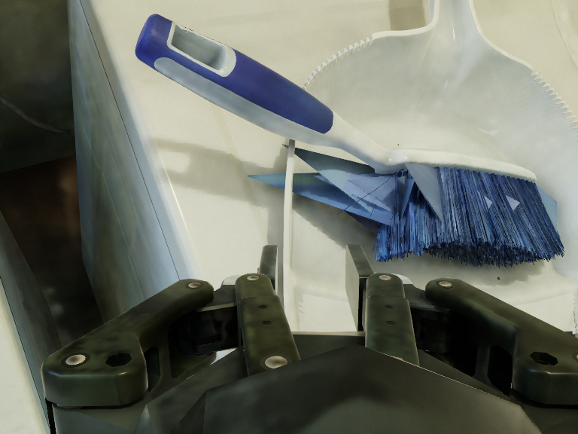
Who's closer to the camera, the surface at 465,412 or the surface at 59,207?
Answer:
the surface at 465,412
camera to the surface at 536,113 distance pls
Answer in millimeters.
Answer:
363 mm
Please tell me whether the surface at 564,194 or the surface at 65,215 is farther from the camera.
Answer:
the surface at 65,215
Can you tell how far the surface at 223,238 is from the camera in millimeters?
Answer:
283 mm
